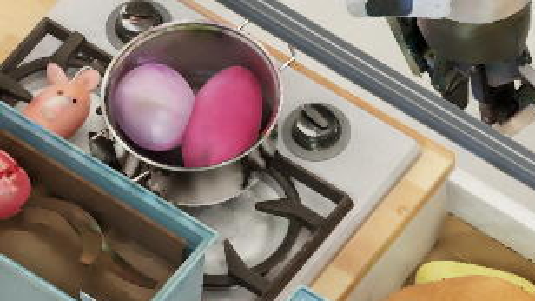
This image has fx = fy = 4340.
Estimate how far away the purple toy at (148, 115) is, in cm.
308.5
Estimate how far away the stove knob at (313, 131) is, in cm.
314.0
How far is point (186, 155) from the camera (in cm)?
307.3
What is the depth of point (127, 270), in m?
2.93
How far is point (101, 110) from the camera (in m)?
3.13
